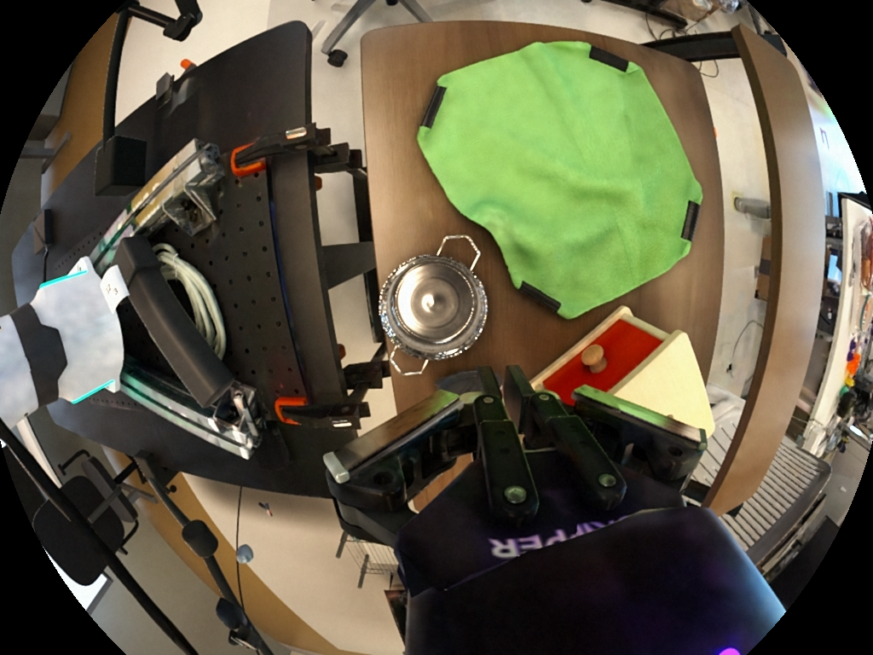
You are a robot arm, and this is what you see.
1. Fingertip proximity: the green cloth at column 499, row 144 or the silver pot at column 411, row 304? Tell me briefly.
Nearer: the silver pot
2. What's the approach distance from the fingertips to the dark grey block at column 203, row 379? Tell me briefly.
Roughly 6.1 cm.
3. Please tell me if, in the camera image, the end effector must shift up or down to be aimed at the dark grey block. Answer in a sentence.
Nudge it down.
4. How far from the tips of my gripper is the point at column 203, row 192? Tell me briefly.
About 32.3 cm straight-line.
